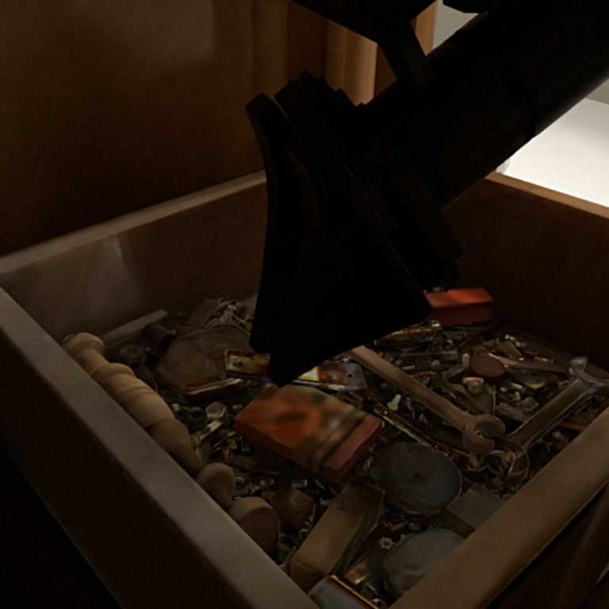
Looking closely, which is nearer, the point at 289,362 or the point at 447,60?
the point at 447,60

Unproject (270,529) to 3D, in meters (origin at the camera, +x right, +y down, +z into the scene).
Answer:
(-0.014, 0.092, 0.285)

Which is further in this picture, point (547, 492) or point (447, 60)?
point (447, 60)

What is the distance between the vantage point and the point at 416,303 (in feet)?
1.021

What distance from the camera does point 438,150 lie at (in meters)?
0.275

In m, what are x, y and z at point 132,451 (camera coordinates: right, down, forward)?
(-0.063, 0.054, 0.255)

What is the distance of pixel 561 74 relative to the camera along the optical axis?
276 mm

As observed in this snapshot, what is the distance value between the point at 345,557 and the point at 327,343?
0.093m

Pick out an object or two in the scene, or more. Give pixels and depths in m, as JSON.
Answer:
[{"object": "dark disc", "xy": [439, 484], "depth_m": 0.334}, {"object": "long spanner", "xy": [462, 421], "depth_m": 0.364}]

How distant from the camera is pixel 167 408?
0.334 meters

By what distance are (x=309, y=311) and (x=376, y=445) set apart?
0.122m

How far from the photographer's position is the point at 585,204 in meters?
0.425

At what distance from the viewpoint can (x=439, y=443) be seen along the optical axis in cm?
37.2

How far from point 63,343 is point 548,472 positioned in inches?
10.07

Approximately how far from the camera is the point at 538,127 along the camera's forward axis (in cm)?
28.9

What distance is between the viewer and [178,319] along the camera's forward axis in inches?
17.52

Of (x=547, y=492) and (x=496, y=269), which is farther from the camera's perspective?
(x=496, y=269)

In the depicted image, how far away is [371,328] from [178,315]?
0.174 m
